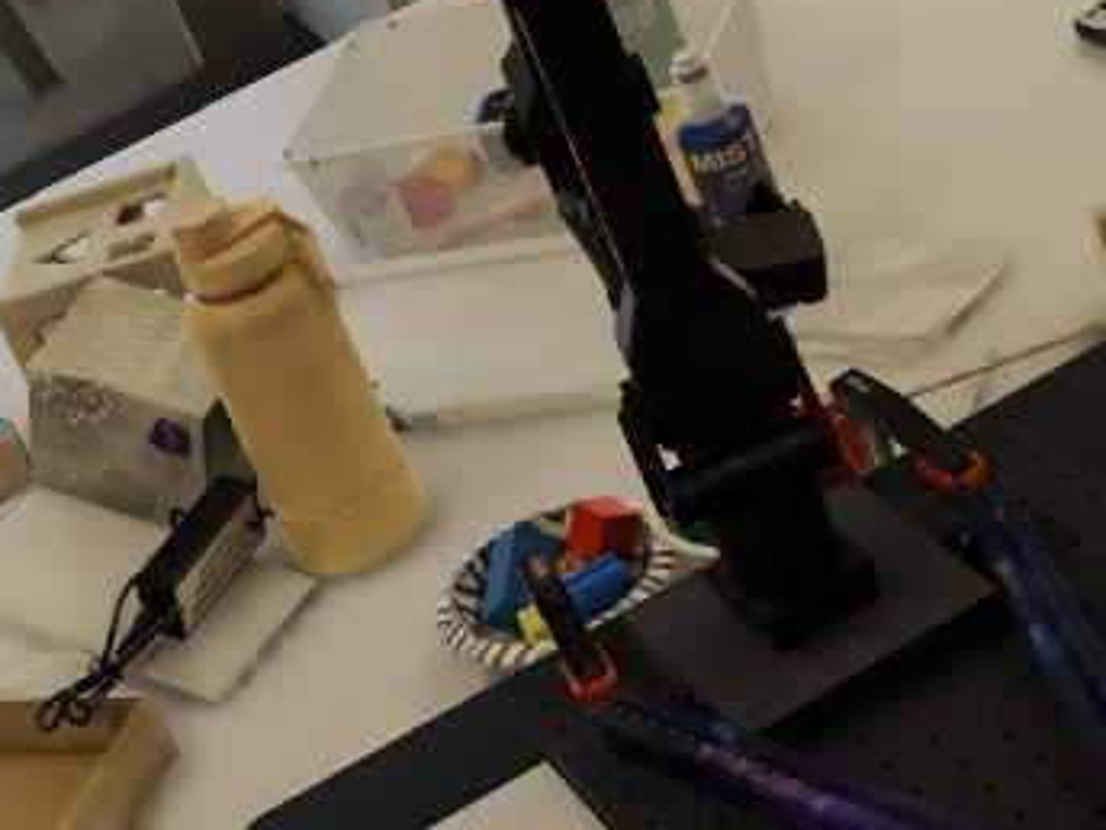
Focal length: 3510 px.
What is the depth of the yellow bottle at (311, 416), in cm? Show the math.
Real span ≈ 8.8 cm
Opposite edges: (244, 447), (372, 388)
Apparent span = √((372 − 244)² + (447 − 388)²) = 141 px
Depth = focal length × real span / apparent span = 3510 × 8.8 / 141 = 219.1 cm
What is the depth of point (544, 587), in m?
1.784
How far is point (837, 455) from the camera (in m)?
1.638
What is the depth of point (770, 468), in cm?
163.2
